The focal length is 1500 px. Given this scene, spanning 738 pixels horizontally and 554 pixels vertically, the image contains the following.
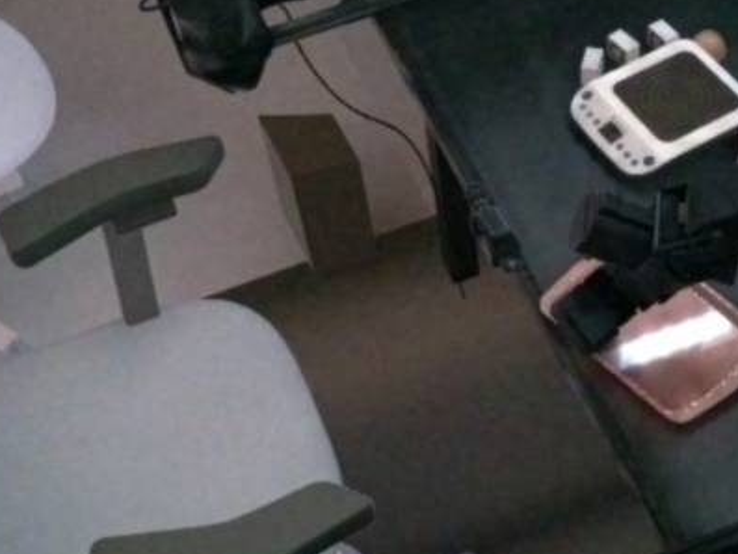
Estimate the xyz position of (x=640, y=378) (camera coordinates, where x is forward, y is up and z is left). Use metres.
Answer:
(1.538, -0.104, -0.279)

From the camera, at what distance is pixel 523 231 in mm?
1679

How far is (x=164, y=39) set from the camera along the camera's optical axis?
3080 mm

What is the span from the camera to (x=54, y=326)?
265.6cm

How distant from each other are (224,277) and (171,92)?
0.50 m

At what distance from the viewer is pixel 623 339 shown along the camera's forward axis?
1.57 metres

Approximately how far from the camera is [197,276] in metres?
2.69

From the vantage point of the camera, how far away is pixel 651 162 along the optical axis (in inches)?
66.07

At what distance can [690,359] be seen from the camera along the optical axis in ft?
5.07

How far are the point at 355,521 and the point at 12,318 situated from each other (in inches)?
50.00

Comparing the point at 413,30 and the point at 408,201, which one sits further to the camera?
the point at 408,201

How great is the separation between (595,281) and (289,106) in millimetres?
1531

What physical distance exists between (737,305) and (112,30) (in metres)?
1.87

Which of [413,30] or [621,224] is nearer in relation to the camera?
[621,224]

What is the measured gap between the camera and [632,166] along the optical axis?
1.69 meters

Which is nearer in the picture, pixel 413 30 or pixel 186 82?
pixel 413 30

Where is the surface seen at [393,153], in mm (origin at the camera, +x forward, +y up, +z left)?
(2811, 232, -45)

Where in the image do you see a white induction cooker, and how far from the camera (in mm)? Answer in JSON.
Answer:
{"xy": [625, 106], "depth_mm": 1731}
